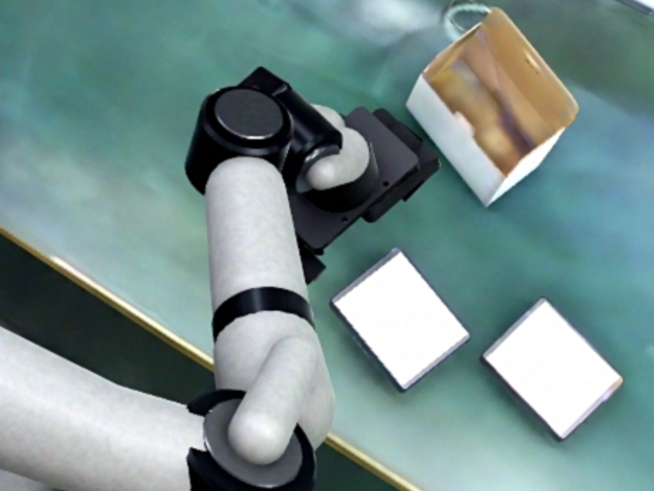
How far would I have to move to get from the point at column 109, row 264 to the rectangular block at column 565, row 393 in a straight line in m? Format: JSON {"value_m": 0.37}
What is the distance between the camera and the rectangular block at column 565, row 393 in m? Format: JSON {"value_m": 2.05}
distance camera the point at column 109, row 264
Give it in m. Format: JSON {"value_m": 2.08}
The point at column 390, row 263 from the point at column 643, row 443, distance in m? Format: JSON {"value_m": 0.25}
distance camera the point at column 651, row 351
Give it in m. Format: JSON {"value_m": 2.10}
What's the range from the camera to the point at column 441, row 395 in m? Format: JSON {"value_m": 2.08}
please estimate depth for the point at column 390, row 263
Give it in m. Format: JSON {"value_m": 2.06}
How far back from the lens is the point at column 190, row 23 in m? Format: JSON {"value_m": 2.12}
